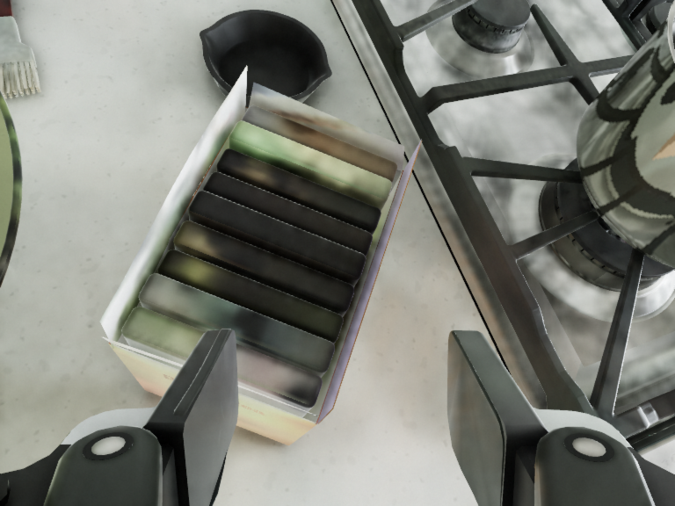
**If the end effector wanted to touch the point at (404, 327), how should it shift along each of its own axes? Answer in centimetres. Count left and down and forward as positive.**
(-4.3, +8.4, +21.2)

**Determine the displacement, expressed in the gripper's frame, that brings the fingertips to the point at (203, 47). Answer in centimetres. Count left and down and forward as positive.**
(+10.0, -9.9, +30.1)

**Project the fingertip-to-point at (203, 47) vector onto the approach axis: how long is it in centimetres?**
30.1

